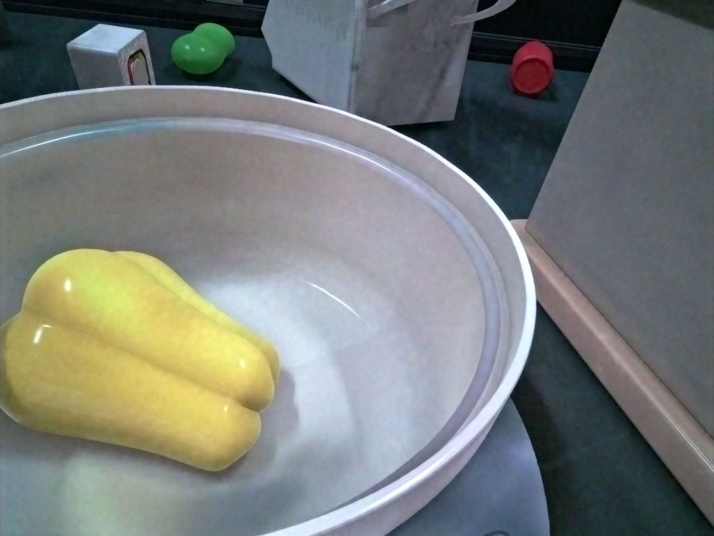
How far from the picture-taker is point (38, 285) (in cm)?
9.9

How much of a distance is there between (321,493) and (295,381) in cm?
3.0

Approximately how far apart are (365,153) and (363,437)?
7.2 centimetres

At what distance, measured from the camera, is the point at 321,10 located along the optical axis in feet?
0.79

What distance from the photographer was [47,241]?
0.12m

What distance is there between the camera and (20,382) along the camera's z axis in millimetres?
92

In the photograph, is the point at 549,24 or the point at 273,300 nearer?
the point at 273,300

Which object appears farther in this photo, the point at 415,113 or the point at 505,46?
the point at 505,46

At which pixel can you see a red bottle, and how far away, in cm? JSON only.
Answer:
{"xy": [538, 72], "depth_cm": 34.3}

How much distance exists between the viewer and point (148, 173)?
128 millimetres

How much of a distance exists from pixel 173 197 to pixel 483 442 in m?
0.11

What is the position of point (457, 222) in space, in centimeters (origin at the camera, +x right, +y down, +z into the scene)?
(2.2, -1.0, 10.6)

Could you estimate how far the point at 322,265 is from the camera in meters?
0.15

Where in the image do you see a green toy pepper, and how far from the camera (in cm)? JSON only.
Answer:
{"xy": [204, 56], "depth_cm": 27.3}

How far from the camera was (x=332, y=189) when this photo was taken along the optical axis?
13.4 centimetres

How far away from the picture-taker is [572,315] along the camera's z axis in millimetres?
152

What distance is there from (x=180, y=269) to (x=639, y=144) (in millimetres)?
138

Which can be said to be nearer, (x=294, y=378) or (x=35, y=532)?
(x=35, y=532)

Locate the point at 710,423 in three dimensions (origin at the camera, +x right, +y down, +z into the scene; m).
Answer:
(0.087, 0.038, 0.118)
